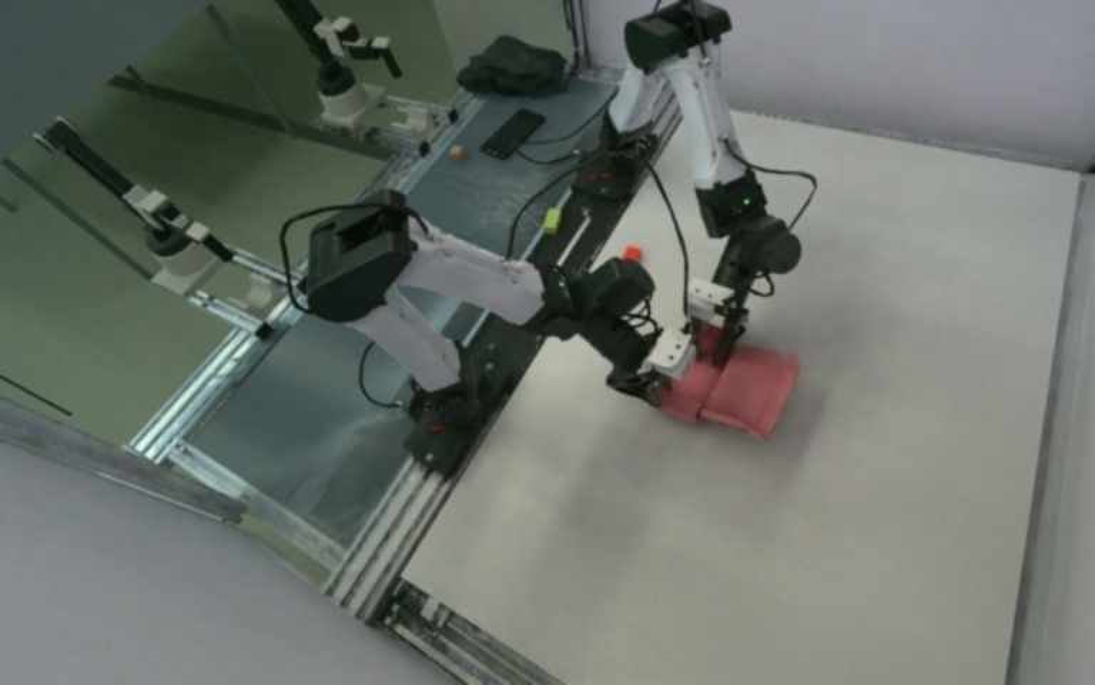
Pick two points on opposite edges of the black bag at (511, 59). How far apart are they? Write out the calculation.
Real size: about 13.5 cm
Edges: (510, 96), (513, 37)
Apparent size = sqrt((513 - 510)^2 + (96 - 37)^2) = 59 px
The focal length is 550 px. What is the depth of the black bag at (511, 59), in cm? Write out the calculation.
Distance from the camera = focal length * real size / apparent size = 550 * 13.5 / 59 = 125.8 cm
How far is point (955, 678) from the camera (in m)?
0.621
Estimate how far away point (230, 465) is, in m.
0.928
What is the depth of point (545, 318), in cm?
67.0
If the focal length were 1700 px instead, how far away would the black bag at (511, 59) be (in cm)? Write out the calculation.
Distance from the camera = focal length * real size / apparent size = 1700 * 13.5 / 59 = 389.0 cm
